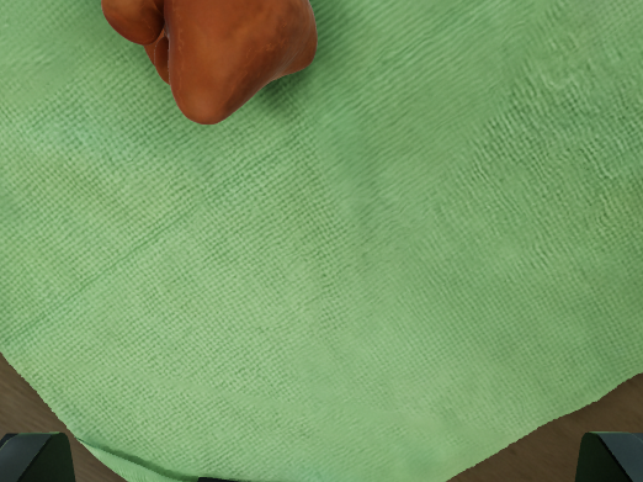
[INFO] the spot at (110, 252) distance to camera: 0.19 meters
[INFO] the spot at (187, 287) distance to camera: 0.19 meters
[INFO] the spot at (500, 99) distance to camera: 0.17 meters
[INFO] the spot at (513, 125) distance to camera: 0.17 meters
